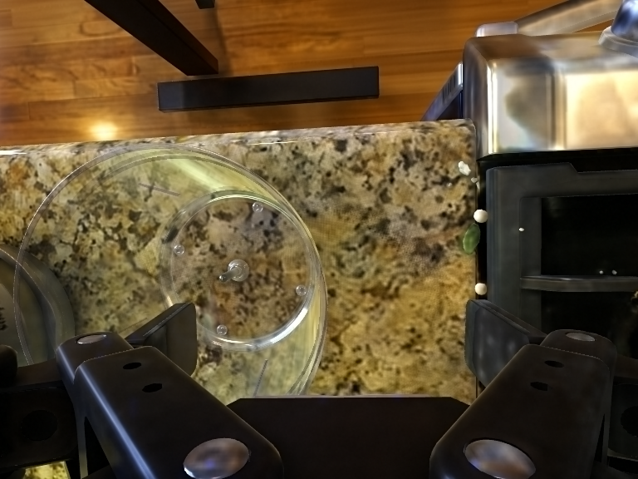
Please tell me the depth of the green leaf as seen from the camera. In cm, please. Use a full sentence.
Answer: The distance between the lens and the green leaf is 24.3 centimeters.
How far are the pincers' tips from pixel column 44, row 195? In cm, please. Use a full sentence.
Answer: The gap from the gripper tips to pixel column 44, row 195 is around 24.7 centimeters.
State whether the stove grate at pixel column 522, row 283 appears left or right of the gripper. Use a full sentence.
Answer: From the hand's current position, the stove grate is to the right.
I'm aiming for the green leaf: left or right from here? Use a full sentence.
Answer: Measured against the claw, the green leaf lies right.
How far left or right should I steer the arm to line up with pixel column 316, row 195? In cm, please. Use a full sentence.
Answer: The left/right displacement of pixel column 316, row 195 relative to the tool tip is 0.5 centimeters left.
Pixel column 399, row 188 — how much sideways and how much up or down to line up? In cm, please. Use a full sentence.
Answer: To line the gripper up with pixel column 399, row 188, it should move 4.8 centimeters right and 5.0 centimeters up.
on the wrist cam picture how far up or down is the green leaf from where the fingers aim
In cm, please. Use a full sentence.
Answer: In the gripper frame, the vertical correction needed to align with the green leaf is 1.8 centimeters up.
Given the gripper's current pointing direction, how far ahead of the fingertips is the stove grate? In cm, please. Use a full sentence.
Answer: The forward offset of the stove grate from the gripper's fingertips along the approach axis is 8.9 centimeters.
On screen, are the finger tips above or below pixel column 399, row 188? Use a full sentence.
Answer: The finger tips appear below pixel column 399, row 188 in the image.
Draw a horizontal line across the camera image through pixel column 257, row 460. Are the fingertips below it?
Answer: No.
